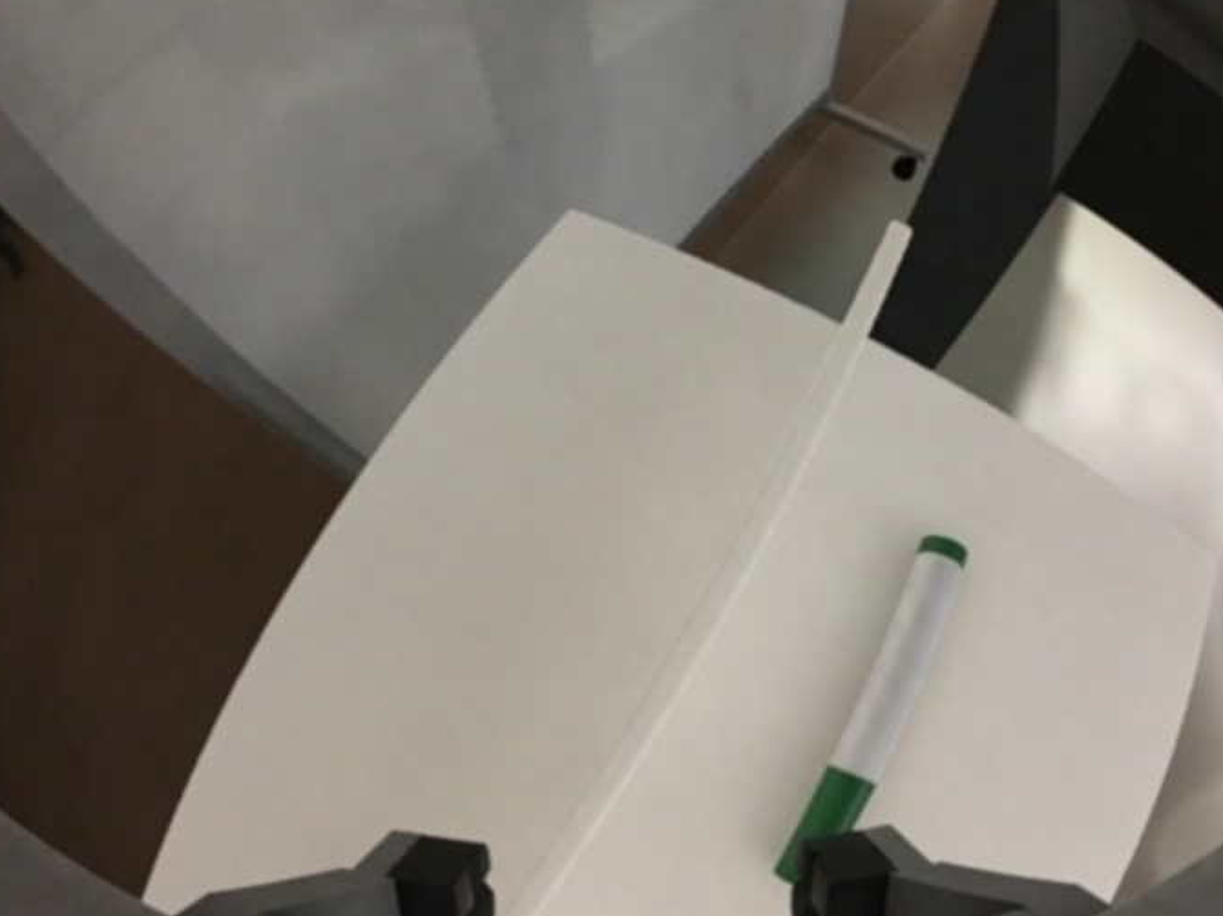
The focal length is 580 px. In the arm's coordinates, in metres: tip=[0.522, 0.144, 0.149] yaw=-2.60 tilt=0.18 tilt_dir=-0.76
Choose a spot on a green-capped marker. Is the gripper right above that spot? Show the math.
Green-capped marker: pixel (862, 761)
Where the gripper would land: (659, 767)
Offset right in the picture ≈ 0.066 m
Offset up in the picture ≈ 0.000 m
Picture right, in the arm's axes = (cos(yaw), sin(yaw)) = (cos(-2.60), sin(-2.60)) = (-0.857, -0.516)
Picture up, in the arm's axes = (-sin(yaw), cos(yaw)) = (0.516, -0.857)
Move = offset right × picture right + offset up × picture up = 0.066 × (-0.857, -0.516) + 0.000 × (0.516, -0.857) = (-0.057, -0.034) m
Goal = tip + move = (0.522, 0.144) + (-0.057, -0.034) = (0.465, 0.110) m
Length of the move = √((-0.057)² + (-0.034)²) = 0.066 m
Lined up (within 0.02 m)? 0.066 ≥ 0.02, so no
